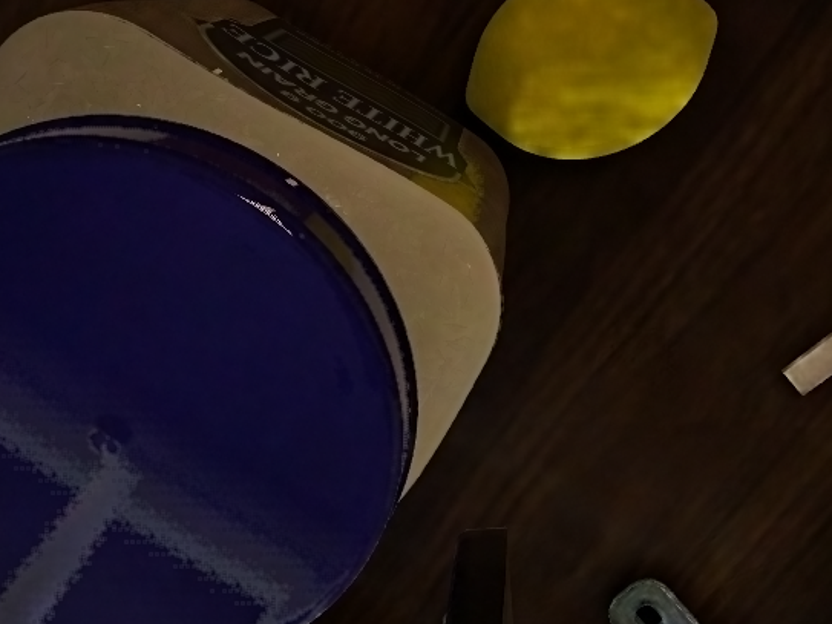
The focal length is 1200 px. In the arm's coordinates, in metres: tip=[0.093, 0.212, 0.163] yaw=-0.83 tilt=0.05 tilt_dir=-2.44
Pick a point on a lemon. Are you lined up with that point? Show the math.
Lemon: at (558, 94)
Spot straight below the gripper: (647, 250)
Error right in the image ≈ -0.024 m
Error up in the image ≈ 0.048 m
Image right, in the arm's axes = (cos(yaw), sin(yaw)) = (cos(-0.83), sin(-0.83)) = (0.675, -0.738)
Image up, in the arm's axes = (-sin(yaw), cos(yaw)) = (0.738, 0.675)
Move = error right × image right + error up × image up = -0.024 × (0.675, -0.738) + 0.048 × (0.738, 0.675) = (0.019, 0.050) m
Goal = tip + move = (0.093, 0.212) + (0.019, 0.050) = (0.112, 0.262) m
Length of the move = √(0.019² + 0.050²) = 0.053 m
Lined up (within 0.02 m)? 0.053 ≥ 0.02, so no
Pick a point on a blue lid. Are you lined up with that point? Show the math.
Blue lid: at (155, 333)
Spot straight below the gripper: (647, 250)
Error right in the image ≈ -0.090 m
Error up in the image ≈ 0.028 m (measured parallel to the ground, though from here the point appears below the landing spot)
Image right, in the arm's axes = (cos(yaw), sin(yaw)) = (cos(-0.83), sin(-0.83)) = (0.675, -0.738)
Image up, in the arm's axes = (-sin(yaw), cos(yaw)) = (0.738, 0.675)
Move = error right × image right + error up × image up = -0.090 × (0.675, -0.738) + 0.028 × (0.738, 0.675) = (-0.040, 0.085) m
Goal = tip + move = (0.093, 0.212) + (-0.040, 0.085) = (0.053, 0.297) m
Length of the move = √((-0.040)² + 0.085²) = 0.094 m
Lined up (within 0.02 m)? 0.094 ≥ 0.02, so no
